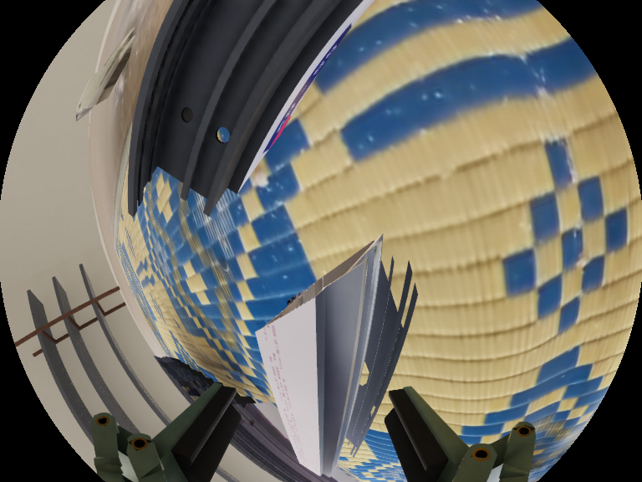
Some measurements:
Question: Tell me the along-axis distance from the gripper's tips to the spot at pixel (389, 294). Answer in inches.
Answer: Approx. 0.4 inches

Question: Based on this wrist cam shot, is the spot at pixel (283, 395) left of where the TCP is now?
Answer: Yes

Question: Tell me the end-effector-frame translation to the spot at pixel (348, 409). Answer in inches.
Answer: 0.9 inches right, 1.4 inches down, 1.2 inches forward

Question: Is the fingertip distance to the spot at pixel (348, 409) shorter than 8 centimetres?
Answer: Yes

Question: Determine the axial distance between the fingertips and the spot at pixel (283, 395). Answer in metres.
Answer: Approx. 0.013 metres

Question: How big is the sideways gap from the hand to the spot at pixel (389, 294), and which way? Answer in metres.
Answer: 0.040 metres right

